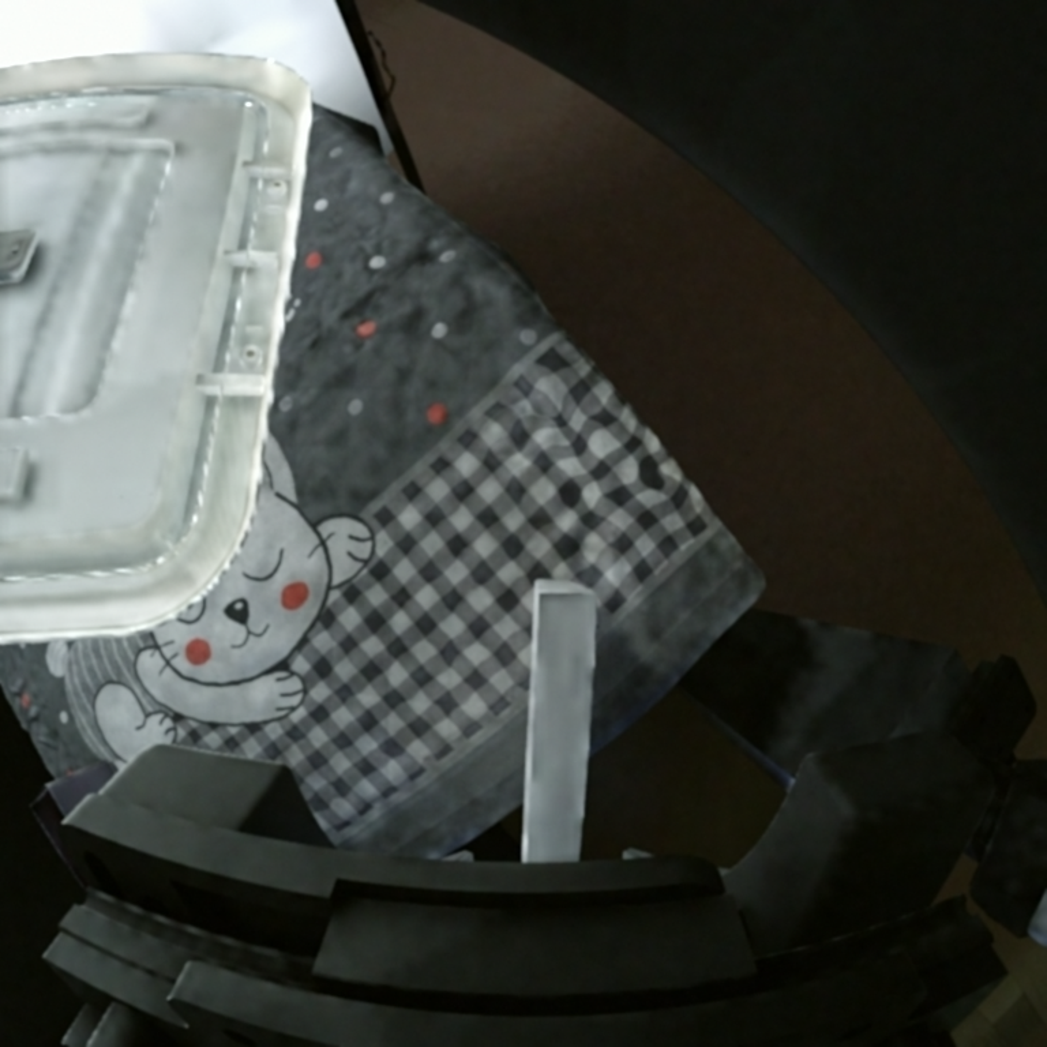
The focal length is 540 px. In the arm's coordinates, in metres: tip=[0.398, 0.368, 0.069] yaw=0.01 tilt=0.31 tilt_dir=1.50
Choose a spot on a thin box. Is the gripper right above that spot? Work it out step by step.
Thin box: pixel (550, 736)
Going straight down, the gripper lands at: (544, 803)
Gap right in the picture ≈ 0.002 m
Gap up in the picture ≈ 0.026 m
Picture right, in the arm's axes = (cos(yaw), sin(yaw)) = (cos(0.01), sin(0.01)) = (1.000, 0.010)
Picture up, in the arm's axes = (-sin(yaw), cos(yaw)) = (-0.010, 1.000)
Move = gap right × picture right + gap up × picture up = 0.002 × (1.000, 0.010) + 0.026 × (-0.010, 1.000) = (0.002, 0.026) m
New position = tip + move = (0.398, 0.368) + (0.002, 0.026) = (0.400, 0.394) m
Distance to move = √(0.002² + 0.026²) = 0.026 m
Lined up (within 0.02 m)? 0.026 ≥ 0.02, so no
